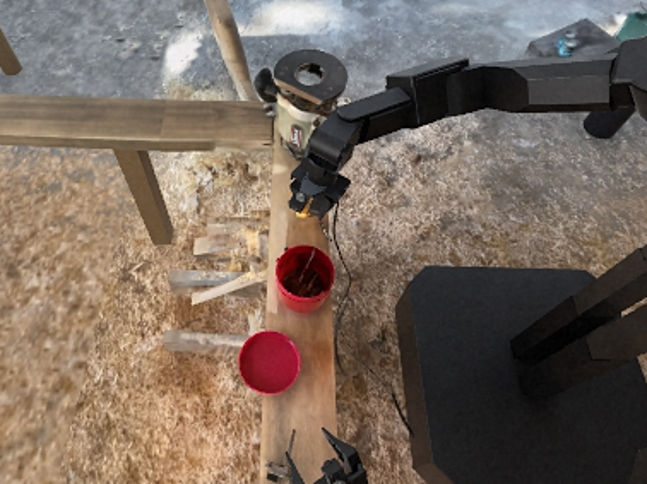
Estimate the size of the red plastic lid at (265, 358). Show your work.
True size: about 12.1 cm
Opposite edges: (247, 340), (292, 385)
Size in the image = sqrt((292 - 247)^2 + (385 - 340)^2) = 64 px
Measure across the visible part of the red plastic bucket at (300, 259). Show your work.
True size: about 13.5 cm
Opposite edges: (287, 307), (317, 248)
Size in the image = sqrt((317 - 287)^2 + (307 - 248)^2) = 66 px
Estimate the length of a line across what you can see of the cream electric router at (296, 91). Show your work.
True size: about 19.2 cm
Opposite edges: (277, 119), (324, 51)
Size in the image = sqrt((324 - 277)^2 + (119 - 51)^2) = 83 px
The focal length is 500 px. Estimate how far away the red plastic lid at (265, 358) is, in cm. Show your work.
Depth = focal length * true size / size in the image = 500 * 12.1 / 64 = 94.5 cm
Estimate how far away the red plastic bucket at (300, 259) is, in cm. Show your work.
Depth = focal length * true size / size in the image = 500 * 13.5 / 66 = 102.3 cm
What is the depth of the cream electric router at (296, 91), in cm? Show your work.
Depth = focal length * true size / size in the image = 500 * 19.2 / 83 = 115.7 cm
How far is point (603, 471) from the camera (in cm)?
124.4
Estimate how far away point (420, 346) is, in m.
1.421
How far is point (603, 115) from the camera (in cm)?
205.5
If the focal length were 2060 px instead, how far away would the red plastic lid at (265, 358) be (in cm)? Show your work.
Depth = focal length * true size / size in the image = 2060 * 12.1 / 64 = 389.5 cm
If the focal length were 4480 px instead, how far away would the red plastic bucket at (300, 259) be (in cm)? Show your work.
Depth = focal length * true size / size in the image = 4480 * 13.5 / 66 = 916.4 cm
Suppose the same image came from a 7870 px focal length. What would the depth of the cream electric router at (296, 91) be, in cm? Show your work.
Depth = focal length * true size / size in the image = 7870 * 19.2 / 83 = 1820.5 cm
